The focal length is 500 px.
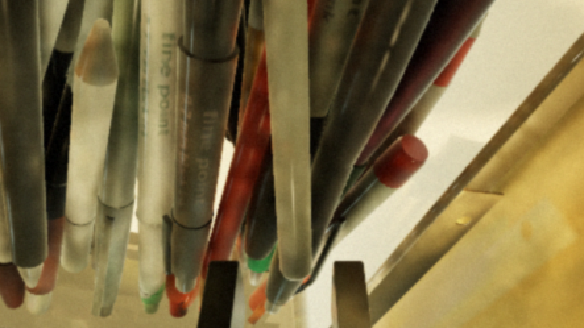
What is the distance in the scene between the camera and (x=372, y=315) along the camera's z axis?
0.23 metres

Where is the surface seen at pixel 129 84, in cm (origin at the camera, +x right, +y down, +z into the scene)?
(-3.7, -1.8, 11.6)

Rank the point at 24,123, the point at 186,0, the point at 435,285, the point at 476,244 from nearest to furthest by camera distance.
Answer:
the point at 186,0 < the point at 24,123 < the point at 476,244 < the point at 435,285

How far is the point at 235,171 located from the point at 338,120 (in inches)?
1.25

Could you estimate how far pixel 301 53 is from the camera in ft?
0.32

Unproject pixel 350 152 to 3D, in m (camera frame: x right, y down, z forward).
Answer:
(0.013, -0.003, 0.113)

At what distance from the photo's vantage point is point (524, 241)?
16.9 cm

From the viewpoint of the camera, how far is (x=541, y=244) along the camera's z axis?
0.16m

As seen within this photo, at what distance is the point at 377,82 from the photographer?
0.10 metres

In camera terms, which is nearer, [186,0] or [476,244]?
[186,0]

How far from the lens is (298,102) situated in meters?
0.10

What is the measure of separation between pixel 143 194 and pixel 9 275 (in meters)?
0.06

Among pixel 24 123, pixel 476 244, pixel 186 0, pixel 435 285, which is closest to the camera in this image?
pixel 186 0

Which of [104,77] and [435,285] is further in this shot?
[435,285]

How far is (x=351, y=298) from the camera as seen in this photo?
0.11 metres

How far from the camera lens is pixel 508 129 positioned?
101mm

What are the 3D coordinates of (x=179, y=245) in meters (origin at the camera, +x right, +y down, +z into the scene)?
(-0.031, 0.023, 0.140)

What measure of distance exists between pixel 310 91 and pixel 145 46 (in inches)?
1.41

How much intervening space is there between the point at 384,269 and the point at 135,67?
0.09 meters

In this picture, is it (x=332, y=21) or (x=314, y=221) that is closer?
(x=332, y=21)

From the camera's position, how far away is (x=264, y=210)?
12.8 centimetres

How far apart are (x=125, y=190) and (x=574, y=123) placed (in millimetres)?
141

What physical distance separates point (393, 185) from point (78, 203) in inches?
3.48
